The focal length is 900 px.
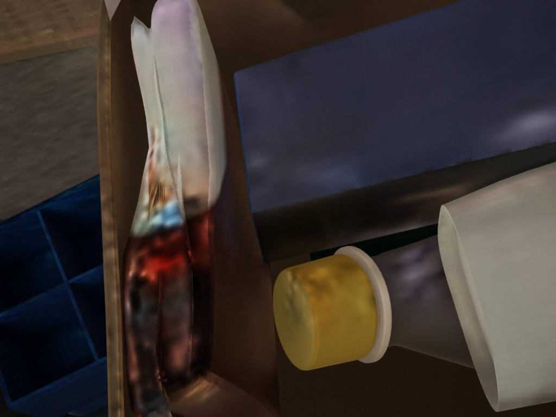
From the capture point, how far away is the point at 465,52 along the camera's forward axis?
0.22 m

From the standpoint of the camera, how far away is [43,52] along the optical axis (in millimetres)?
1256

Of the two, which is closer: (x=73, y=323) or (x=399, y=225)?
(x=399, y=225)

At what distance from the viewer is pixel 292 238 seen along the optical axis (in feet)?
0.79

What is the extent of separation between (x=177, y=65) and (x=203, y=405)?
3.21 inches

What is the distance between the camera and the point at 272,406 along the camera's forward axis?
292mm

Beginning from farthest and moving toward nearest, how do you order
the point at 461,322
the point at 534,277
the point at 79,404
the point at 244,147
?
the point at 79,404 > the point at 461,322 > the point at 244,147 > the point at 534,277

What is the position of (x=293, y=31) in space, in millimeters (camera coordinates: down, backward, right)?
(-54, -276, 5)

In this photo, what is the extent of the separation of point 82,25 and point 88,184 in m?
0.95

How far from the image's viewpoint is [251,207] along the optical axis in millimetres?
216

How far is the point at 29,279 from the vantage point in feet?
1.13

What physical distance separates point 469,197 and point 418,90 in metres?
0.03

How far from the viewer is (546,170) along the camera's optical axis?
8.24 inches

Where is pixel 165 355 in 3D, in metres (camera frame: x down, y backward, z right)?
(0.032, -0.194, -0.024)

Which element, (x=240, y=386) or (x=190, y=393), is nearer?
(x=190, y=393)

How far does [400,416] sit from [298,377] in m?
0.04

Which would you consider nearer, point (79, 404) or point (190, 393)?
point (190, 393)

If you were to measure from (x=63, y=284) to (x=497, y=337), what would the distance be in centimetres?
16.5

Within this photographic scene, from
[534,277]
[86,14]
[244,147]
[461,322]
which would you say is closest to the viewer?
[534,277]

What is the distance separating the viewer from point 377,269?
0.24 metres

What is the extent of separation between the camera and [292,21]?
0.27 metres

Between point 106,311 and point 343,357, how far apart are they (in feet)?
0.24

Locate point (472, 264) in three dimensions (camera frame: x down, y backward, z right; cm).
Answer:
(1.2, -19.5, 4.2)
